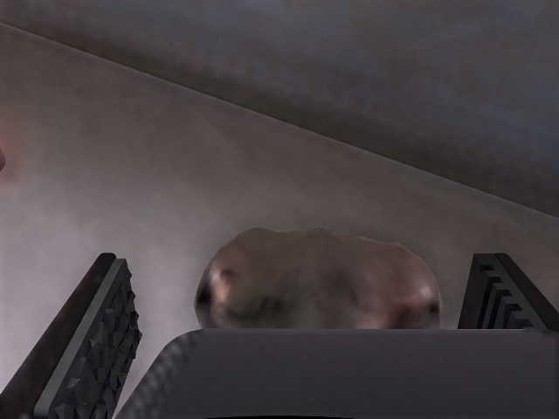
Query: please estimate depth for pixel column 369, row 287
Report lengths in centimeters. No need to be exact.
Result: 9cm
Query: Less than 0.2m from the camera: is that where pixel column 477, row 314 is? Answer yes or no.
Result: yes
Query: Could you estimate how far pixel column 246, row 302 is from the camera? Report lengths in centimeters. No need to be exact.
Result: 9cm
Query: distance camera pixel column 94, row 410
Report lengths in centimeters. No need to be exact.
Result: 8cm
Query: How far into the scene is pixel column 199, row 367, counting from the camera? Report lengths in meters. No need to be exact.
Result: 0.02m
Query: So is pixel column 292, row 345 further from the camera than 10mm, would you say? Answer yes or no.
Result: yes
